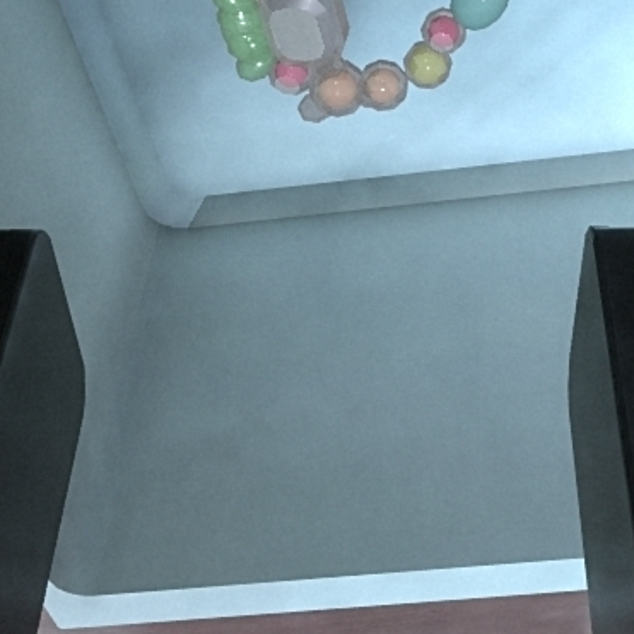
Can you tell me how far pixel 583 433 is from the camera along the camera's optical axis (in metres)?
0.10

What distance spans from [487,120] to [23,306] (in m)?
0.19

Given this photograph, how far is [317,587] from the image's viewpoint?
0.767 ft

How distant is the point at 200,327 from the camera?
0.898 ft

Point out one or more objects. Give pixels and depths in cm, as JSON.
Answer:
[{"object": "colourful charm bracelet", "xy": [308, 45], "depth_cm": 24.5}]

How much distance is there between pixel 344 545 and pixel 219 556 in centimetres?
2.3

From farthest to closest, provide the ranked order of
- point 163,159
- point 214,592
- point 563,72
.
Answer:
point 163,159 → point 563,72 → point 214,592

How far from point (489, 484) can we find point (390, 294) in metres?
0.05

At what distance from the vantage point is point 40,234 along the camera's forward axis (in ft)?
0.34

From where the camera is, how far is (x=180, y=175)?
28.8 cm

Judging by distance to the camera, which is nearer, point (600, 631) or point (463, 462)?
point (600, 631)

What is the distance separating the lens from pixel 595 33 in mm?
253

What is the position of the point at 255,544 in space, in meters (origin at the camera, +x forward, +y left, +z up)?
(0.239, 0.011, -0.040)

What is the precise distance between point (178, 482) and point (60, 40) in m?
0.09

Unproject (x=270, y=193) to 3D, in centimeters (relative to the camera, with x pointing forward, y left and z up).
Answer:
(29.0, 1.0, 2.7)

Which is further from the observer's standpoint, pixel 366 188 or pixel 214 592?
pixel 366 188

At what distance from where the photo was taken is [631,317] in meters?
0.09

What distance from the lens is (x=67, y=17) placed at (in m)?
0.25
